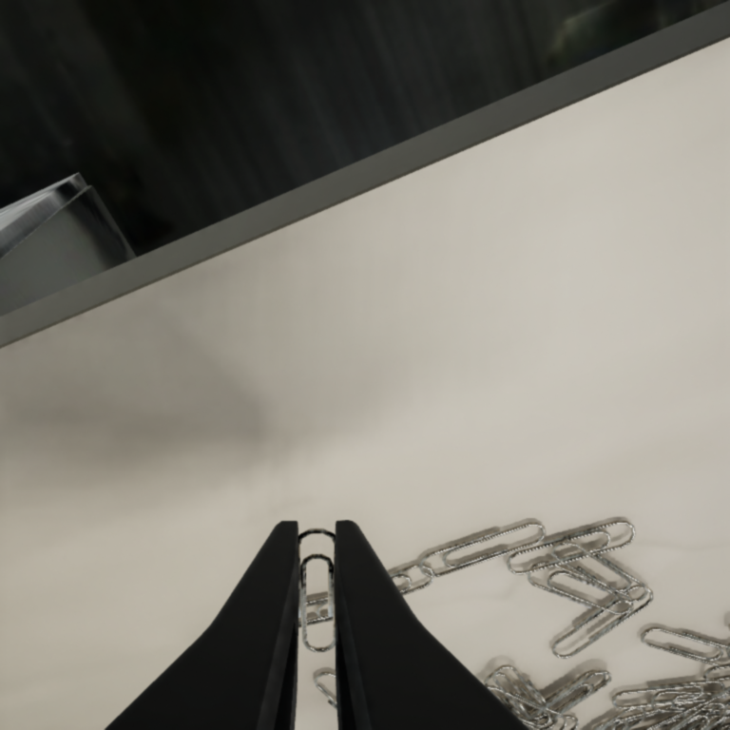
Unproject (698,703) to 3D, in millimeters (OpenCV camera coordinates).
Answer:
(85, 86, 173)

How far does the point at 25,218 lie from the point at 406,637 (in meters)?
0.679

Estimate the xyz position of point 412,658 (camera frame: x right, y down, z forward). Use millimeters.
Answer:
(5, 29, 67)

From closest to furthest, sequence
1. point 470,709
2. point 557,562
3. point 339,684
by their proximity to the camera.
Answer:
point 470,709 < point 339,684 < point 557,562

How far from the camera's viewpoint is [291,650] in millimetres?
96

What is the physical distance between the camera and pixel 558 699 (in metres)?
0.168

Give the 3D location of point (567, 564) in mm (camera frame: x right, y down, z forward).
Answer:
(45, 44, 149)

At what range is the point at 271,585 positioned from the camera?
83 millimetres

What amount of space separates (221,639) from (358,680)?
0.58 inches

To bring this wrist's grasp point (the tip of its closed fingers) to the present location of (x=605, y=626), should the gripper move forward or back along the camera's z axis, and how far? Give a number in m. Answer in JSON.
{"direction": "forward", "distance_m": 0.049}

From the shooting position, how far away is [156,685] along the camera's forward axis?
0.062 metres

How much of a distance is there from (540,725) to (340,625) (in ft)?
0.366

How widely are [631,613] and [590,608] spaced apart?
0.010 m

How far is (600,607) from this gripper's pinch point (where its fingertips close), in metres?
0.080

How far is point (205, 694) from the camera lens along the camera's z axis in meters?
0.060

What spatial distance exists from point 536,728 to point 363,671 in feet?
0.431

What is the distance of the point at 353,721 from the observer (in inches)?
3.57

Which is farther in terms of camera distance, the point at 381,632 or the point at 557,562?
the point at 557,562

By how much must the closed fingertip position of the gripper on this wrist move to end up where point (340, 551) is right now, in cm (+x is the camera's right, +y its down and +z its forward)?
(0.4, -0.4, -1.7)

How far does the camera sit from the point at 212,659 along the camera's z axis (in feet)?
0.217

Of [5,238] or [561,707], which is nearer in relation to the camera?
[561,707]

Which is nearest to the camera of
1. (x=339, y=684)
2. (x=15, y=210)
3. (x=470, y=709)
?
(x=470, y=709)

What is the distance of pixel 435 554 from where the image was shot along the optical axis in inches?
5.75

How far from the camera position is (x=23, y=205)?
719 millimetres

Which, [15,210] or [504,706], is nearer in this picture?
[504,706]

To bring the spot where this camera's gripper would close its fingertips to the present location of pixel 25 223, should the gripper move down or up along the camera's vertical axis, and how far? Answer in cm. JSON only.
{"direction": "up", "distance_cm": 16.3}

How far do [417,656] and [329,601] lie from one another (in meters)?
0.049
